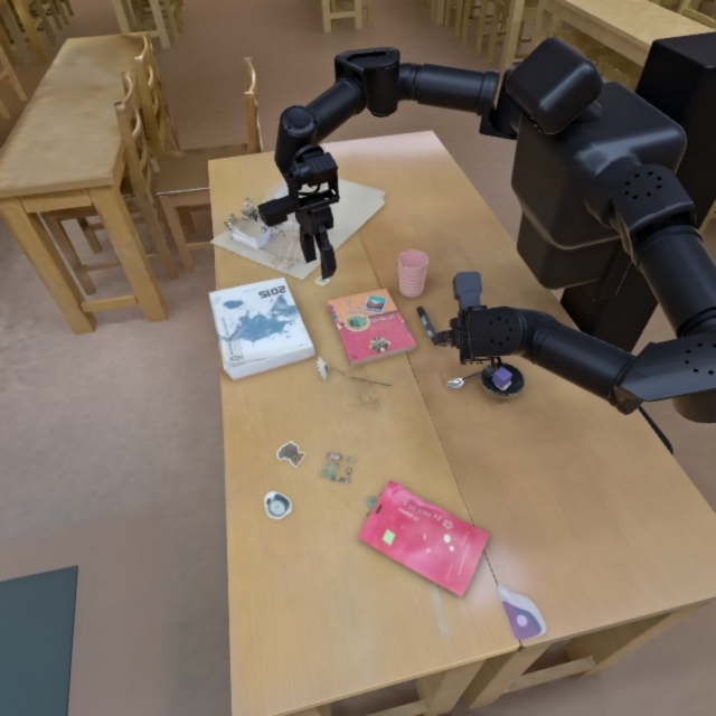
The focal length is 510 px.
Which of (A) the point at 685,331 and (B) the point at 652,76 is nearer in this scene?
(A) the point at 685,331

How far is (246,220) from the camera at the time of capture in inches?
60.37

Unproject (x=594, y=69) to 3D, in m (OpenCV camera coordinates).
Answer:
(0.371, -0.452, 0.799)

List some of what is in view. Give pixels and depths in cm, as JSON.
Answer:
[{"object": "pink packet", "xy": [454, 550], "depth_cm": 89.5}, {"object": "pink cup", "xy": [416, 262], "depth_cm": 135.6}]

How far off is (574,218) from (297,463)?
70.8cm

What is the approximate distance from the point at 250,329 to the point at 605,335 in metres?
0.905

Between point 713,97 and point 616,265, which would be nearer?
point 713,97

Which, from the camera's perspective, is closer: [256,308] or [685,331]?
[685,331]

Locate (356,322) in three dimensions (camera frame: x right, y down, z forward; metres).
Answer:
(-0.004, -0.089, 1.281)

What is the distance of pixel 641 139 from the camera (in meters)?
0.854

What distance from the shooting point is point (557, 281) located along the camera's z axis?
110.3 cm

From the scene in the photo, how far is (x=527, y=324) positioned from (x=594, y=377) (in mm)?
120

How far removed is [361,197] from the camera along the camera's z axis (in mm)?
1703

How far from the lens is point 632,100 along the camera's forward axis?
92.6cm

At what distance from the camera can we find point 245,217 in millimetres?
1584

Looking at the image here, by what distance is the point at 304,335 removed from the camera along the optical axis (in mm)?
1239

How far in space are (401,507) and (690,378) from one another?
53.2 centimetres

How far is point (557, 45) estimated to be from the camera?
0.845 m
